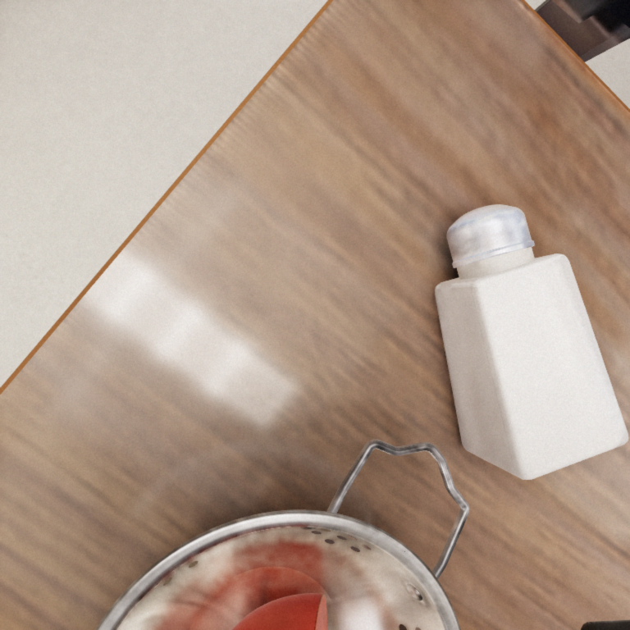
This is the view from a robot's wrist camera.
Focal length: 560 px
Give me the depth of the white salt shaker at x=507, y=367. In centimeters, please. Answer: 15.3 cm
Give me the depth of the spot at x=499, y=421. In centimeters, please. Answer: 15.6 cm
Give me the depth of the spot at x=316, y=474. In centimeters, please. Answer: 17.4 cm
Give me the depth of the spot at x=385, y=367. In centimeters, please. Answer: 17.9 cm
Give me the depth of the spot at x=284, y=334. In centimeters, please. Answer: 17.1 cm
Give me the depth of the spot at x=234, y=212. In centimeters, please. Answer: 16.7 cm
